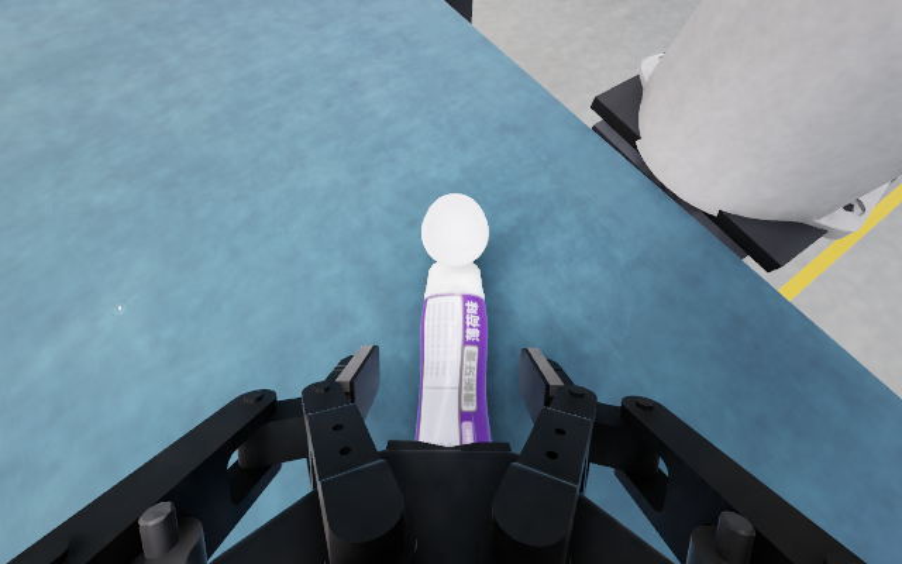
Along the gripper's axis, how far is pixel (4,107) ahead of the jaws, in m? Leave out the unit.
0.13

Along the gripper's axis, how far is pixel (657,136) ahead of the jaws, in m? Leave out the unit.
0.10

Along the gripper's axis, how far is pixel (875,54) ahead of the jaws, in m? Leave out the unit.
0.01

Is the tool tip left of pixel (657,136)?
yes

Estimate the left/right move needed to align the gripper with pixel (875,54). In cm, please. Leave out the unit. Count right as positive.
18

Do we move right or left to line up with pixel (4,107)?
left

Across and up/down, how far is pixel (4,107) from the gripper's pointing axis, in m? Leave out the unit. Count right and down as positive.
[-0.35, -0.15]

